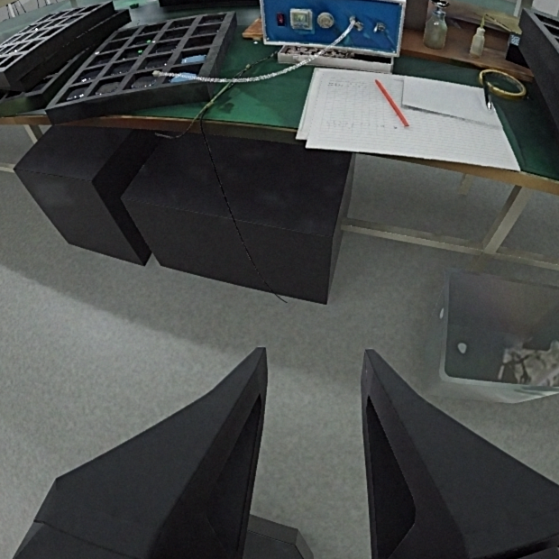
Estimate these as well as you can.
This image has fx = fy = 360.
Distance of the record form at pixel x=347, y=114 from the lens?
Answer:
That's 45.5 centimetres.
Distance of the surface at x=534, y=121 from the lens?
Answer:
That's 44.1 centimetres.
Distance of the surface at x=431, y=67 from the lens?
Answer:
That's 53.0 centimetres.
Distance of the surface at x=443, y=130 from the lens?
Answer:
That's 42.8 centimetres.
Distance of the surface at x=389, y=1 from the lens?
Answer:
That's 40.6 centimetres.
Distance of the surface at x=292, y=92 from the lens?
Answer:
That's 49.7 centimetres.
